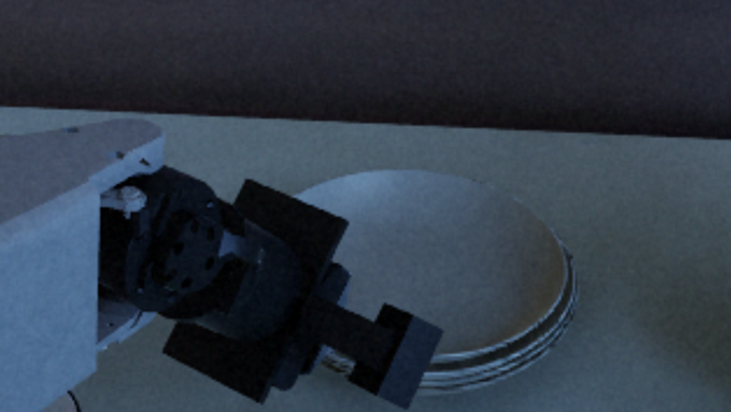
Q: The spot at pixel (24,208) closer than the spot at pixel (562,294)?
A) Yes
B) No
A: A
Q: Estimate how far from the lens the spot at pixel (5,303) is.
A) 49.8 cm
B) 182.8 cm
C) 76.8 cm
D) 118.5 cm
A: A
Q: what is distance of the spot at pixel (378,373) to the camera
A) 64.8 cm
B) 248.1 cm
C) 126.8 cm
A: A
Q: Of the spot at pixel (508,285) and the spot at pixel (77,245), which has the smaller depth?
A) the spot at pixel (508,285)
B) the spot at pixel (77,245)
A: B
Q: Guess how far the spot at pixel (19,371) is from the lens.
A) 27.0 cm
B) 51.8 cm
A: B
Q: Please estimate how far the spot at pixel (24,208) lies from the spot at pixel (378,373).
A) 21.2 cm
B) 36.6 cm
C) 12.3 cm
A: A
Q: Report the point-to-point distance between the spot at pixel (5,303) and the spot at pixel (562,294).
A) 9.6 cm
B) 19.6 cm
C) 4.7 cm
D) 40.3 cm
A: D
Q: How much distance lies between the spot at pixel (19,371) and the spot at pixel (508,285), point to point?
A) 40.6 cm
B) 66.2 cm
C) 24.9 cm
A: A
